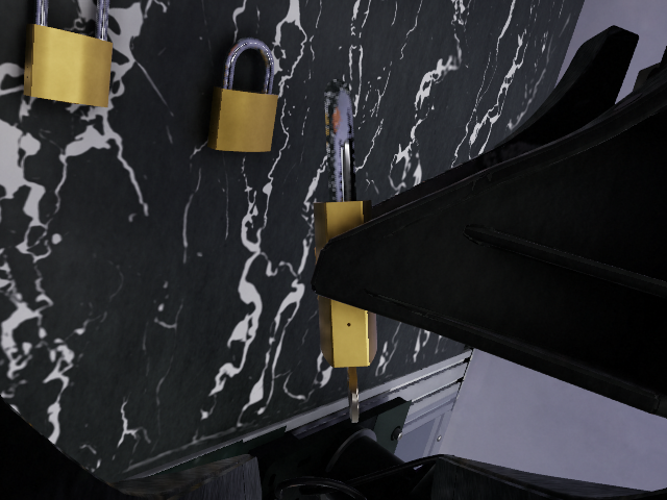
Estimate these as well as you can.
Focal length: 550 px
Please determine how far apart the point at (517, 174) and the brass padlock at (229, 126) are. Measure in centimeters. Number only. 18.9
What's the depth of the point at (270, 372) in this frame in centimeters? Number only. 39.6
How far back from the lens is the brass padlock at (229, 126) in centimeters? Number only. 27.5
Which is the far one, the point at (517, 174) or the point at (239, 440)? point at (239, 440)
